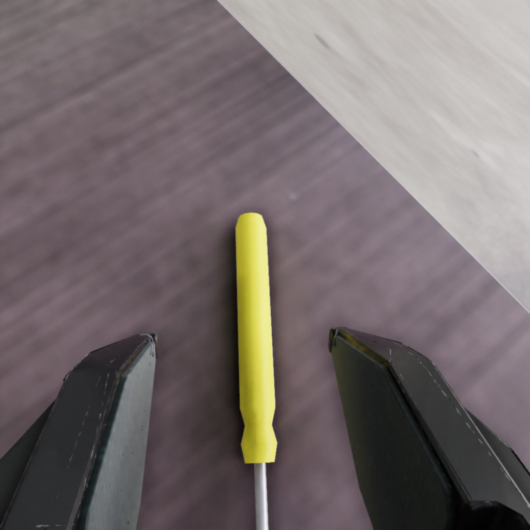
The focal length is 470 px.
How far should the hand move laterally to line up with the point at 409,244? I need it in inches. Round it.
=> Right 2 in
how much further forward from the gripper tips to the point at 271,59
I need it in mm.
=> About 85 mm
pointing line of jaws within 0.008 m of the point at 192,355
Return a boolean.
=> False
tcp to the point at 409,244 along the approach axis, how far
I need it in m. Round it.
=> About 0.03 m
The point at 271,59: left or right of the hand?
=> Right
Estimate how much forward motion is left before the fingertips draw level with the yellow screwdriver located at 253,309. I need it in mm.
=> About 15 mm
